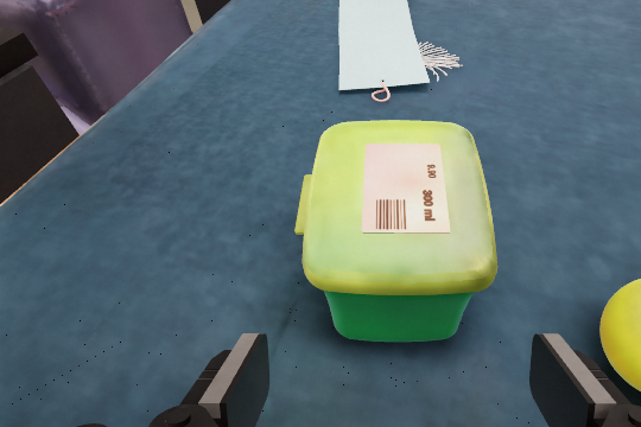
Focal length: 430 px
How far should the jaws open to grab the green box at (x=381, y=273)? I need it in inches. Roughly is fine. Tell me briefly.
Best guess: 3 inches.
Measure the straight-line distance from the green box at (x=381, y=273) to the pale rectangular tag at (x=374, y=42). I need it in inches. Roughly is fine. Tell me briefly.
11 inches or so.
